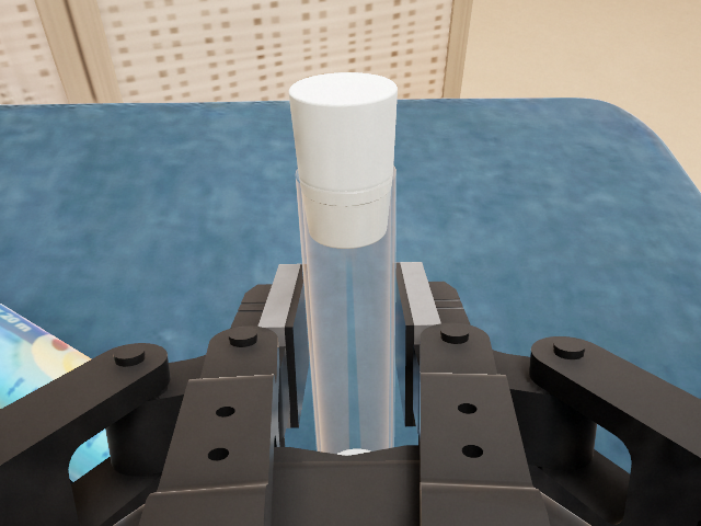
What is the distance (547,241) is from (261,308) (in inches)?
12.01

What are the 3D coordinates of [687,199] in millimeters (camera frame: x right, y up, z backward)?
(224, 42, -442)

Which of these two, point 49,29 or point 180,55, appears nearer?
point 49,29

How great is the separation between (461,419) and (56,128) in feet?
1.614

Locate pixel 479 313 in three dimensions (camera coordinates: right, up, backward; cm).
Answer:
(7.1, -2.8, -36.8)

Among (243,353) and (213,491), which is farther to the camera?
(243,353)

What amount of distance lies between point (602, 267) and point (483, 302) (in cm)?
8.0

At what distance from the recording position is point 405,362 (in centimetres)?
12.6

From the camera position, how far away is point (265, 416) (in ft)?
0.279

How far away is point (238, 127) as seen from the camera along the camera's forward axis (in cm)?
50.2

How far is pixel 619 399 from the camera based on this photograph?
0.096 m

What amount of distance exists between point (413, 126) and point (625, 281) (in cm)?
19.9

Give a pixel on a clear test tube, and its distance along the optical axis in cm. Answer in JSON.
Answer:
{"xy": [366, 330], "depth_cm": 14.1}

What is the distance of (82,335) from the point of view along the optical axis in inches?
13.96

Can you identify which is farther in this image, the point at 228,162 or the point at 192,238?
the point at 228,162

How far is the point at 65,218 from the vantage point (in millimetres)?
424

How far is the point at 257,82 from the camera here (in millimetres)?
902

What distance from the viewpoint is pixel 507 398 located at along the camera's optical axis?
3.46 inches
